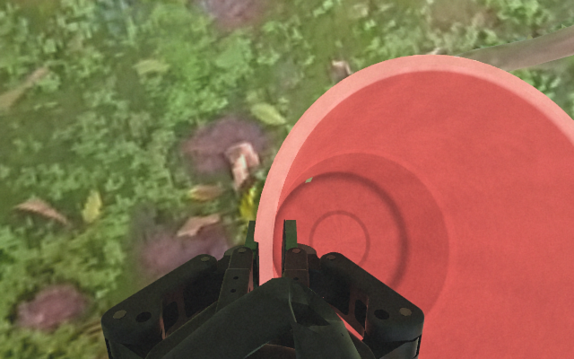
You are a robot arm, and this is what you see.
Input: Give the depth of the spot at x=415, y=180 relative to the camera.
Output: Depth: 40.6 centimeters.
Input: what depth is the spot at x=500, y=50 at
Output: Roughly 47.6 centimeters from the viewpoint.
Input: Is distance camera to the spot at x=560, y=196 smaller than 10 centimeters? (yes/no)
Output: No.
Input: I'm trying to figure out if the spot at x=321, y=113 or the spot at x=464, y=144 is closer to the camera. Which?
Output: The spot at x=321, y=113 is the nearer one.
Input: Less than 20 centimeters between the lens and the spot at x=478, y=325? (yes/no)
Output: No.
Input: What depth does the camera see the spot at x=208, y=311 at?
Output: Estimated at 13.4 centimeters.
